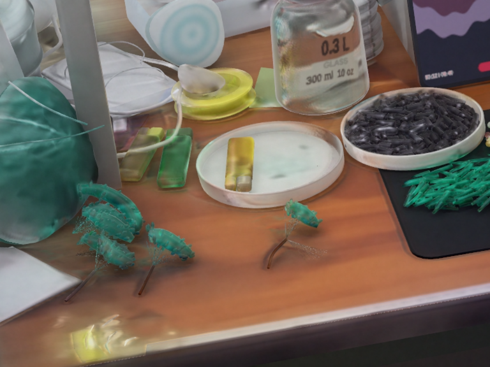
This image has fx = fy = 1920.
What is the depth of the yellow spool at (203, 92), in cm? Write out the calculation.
Physical span: about 7.2 cm
Opposite edges: (171, 90), (255, 97)
Apparent span = sqrt((255 - 171)^2 + (97 - 90)^2) = 84 px
Depth = focal length * physical span / apparent span = 1920 * 7.2 / 84 = 164.6 cm
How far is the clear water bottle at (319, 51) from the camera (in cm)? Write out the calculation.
Physical span: about 9.6 cm
Opposite edges: (316, 3), (324, 114)
Apparent span = sqrt((324 - 316)^2 + (114 - 3)^2) = 111 px
Depth = focal length * physical span / apparent span = 1920 * 9.6 / 111 = 166.1 cm
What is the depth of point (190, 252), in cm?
143.3
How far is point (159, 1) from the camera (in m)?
1.737
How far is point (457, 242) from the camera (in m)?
1.411
